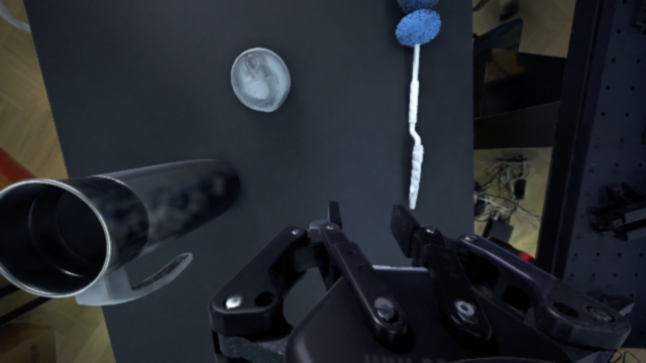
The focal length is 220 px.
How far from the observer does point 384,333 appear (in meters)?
0.060

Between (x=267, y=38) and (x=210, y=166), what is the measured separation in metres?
0.219

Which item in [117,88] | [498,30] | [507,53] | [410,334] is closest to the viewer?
[410,334]

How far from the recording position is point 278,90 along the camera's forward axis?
0.346 metres

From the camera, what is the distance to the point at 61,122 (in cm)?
35.7

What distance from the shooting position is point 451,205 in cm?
38.2

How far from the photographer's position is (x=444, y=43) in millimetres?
347

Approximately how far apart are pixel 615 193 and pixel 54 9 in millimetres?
823

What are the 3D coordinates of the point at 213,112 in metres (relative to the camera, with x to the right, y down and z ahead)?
(-0.179, -0.113, 0.357)

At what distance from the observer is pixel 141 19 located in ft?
1.109

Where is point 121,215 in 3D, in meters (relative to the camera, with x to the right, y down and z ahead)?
(-0.146, 0.024, 0.158)

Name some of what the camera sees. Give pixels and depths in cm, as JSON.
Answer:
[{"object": "blue-tipped white stick", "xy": [412, 28], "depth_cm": 29.8}, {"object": "thermos", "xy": [68, 256], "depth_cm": 17.9}]

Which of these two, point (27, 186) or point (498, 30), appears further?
point (498, 30)

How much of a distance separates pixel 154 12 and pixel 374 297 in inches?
19.10

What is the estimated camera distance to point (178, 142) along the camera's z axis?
363 millimetres

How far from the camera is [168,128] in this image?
0.360m

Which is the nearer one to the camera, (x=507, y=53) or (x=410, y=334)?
(x=410, y=334)

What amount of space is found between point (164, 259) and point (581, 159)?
64.2 cm
